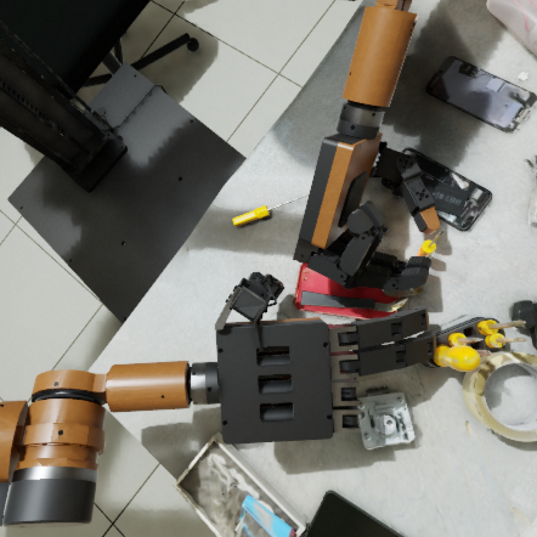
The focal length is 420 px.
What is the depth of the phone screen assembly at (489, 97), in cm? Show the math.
True size ≈ 13.9 cm
Endpoints: (436, 71), (527, 116)
Size in pixels = √((527 - 436)² + (116 - 71)²) = 102 px
Distance = focal length · true size / size in pixels = 420 · 13.9 / 102 = 57.2 cm
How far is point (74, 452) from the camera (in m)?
0.396
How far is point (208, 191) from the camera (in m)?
1.080
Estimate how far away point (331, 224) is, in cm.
45.2
